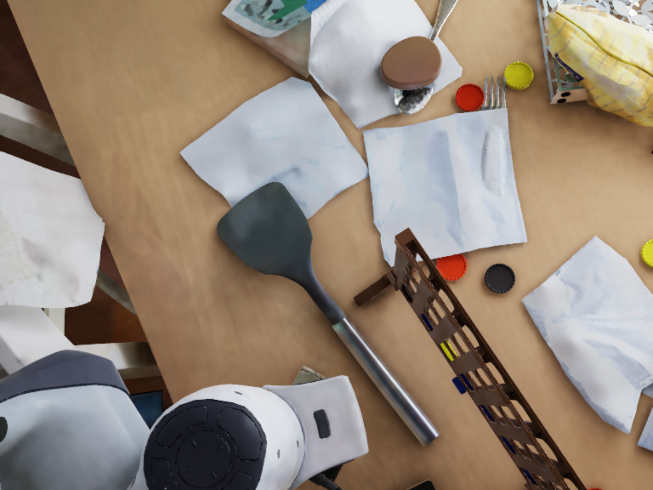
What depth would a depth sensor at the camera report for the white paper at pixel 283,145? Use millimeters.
840
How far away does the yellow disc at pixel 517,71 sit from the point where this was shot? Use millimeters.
849
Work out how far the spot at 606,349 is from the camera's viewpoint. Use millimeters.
762
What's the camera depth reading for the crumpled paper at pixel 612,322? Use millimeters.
777
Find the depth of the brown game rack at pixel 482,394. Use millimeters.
646
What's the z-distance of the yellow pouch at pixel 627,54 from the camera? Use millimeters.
761
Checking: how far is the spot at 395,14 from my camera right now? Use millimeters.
847
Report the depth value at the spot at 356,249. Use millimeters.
821
